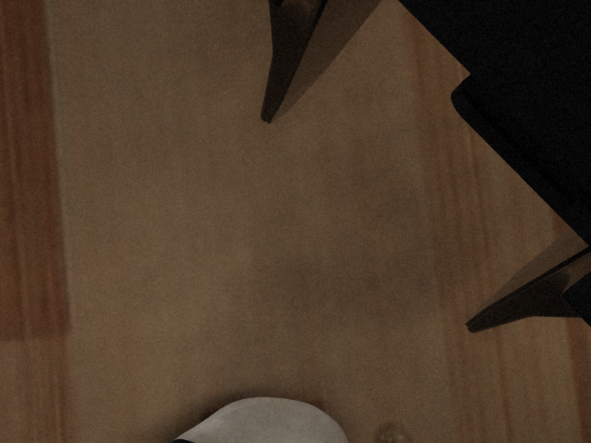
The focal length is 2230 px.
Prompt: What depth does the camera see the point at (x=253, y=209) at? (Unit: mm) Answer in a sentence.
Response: In this image, the depth of the point at (x=253, y=209) is roughly 555 mm.

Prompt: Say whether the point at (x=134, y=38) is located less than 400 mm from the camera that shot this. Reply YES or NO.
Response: NO

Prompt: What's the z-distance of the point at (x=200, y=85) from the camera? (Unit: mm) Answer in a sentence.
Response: The camera is separated from the point at (x=200, y=85) by 564 mm.

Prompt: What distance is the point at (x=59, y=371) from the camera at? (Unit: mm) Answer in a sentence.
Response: The point at (x=59, y=371) has a depth from the camera of 546 mm.

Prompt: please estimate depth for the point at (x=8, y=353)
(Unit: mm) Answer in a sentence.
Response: Measured from the camera, the point at (x=8, y=353) is 548 mm away.

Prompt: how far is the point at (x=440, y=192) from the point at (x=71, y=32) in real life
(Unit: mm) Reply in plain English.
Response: Straight-line distance, the point at (x=71, y=32) to the point at (x=440, y=192): 103 mm.

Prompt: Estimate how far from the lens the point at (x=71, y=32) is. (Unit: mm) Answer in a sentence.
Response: From where the picture was taken, the point at (x=71, y=32) is about 569 mm away.

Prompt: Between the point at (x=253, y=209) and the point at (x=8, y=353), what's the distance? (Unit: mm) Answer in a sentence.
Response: distance from the point at (x=253, y=209) to the point at (x=8, y=353) is roughly 70 mm

